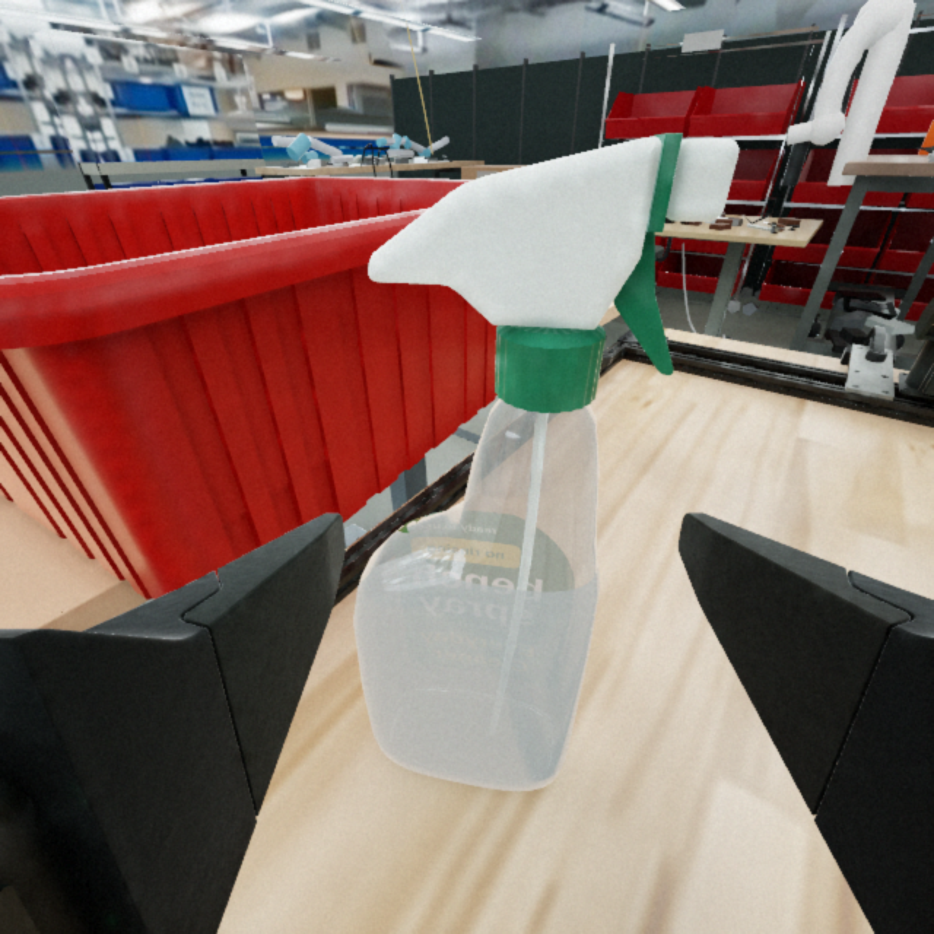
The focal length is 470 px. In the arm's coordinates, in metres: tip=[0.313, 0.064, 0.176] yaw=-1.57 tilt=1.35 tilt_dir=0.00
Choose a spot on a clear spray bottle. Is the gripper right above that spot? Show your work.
Clear spray bottle: at (505, 588)
Spot straight below the gripper: (491, 844)
Offset right in the image ≈ 0.003 m
Offset up in the image ≈ 0.027 m
Image right, in the arm's axes = (cos(yaw), sin(yaw)) = (cos(-1.57), sin(-1.57)) = (0.001, -1.000)
Image up, in the arm's axes = (-sin(yaw), cos(yaw)) = (1.000, 0.001)
Move = offset right × image right + offset up × image up = 0.003 × (0.001, -1.000) + 0.027 × (1.000, 0.001) = (0.027, -0.003) m
Target = tip + move = (0.313, 0.064) + (0.027, -0.003) = (0.340, 0.061) m
Distance to move = √(0.027² + (-0.003)²) = 0.027 m
Lined up (within 0.02 m)? 0.027 ≥ 0.02, so no
